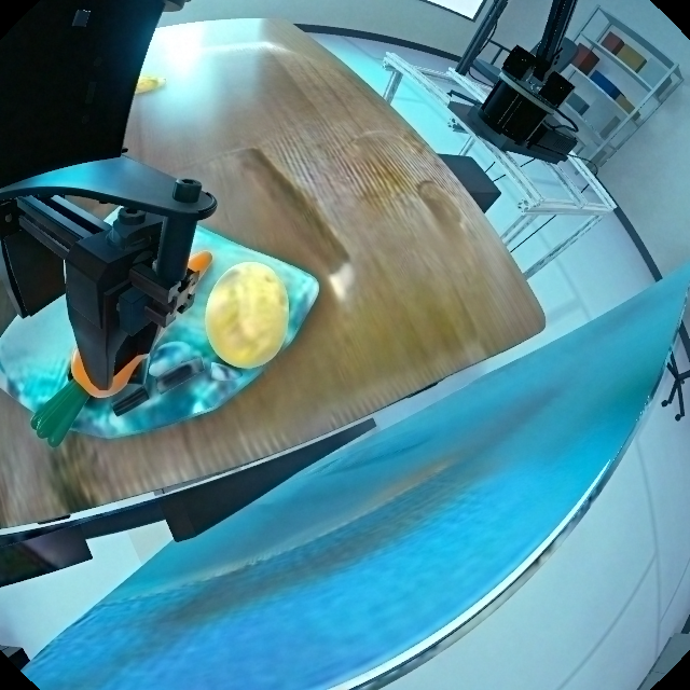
The yellow potato at pixel [256, 326] lies at roughly 124 mm from the camera.
Of the spot at [400, 295] and the spot at [116, 369], the one nearer the lens is the spot at [116, 369].
Comparing how far the spot at [273, 77] and the spot at [188, 378] are from the camera, the nearer is the spot at [188, 378].
In camera coordinates, the spot at [356, 367] has a depth of 177 mm.
Relative to the camera, the spot at [218, 238] sits at a depth of 164 mm.
Seen from the camera, the spot at [271, 450] lies at a depth of 149 mm.
The yellow potato at pixel [256, 326] and the spot at [271, 450] sit about 65 mm from each other.
